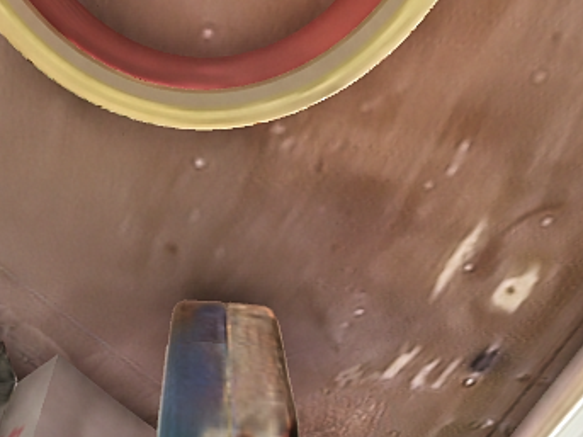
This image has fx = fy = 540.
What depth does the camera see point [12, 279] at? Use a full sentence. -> The scene depth at point [12, 279] is 147 mm.
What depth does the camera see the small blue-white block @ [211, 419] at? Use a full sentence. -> The scene depth at the small blue-white block @ [211, 419] is 107 mm.
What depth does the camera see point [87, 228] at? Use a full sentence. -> The scene depth at point [87, 228] is 141 mm.
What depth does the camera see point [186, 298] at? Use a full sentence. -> The scene depth at point [186, 298] is 157 mm.
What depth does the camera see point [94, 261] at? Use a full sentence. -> The scene depth at point [94, 261] is 147 mm.
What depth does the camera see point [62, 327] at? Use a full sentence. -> The scene depth at point [62, 327] is 158 mm.
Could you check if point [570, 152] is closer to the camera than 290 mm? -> Yes
